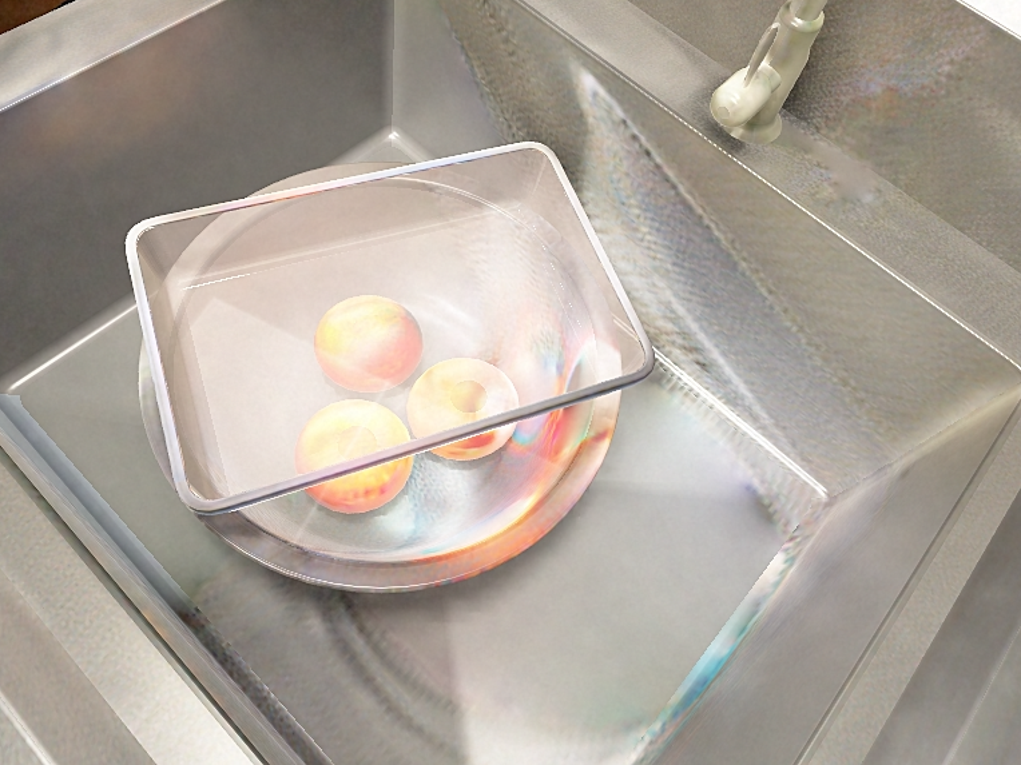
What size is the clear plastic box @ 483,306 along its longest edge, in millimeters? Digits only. 289
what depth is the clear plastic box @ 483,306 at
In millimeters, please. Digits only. 554
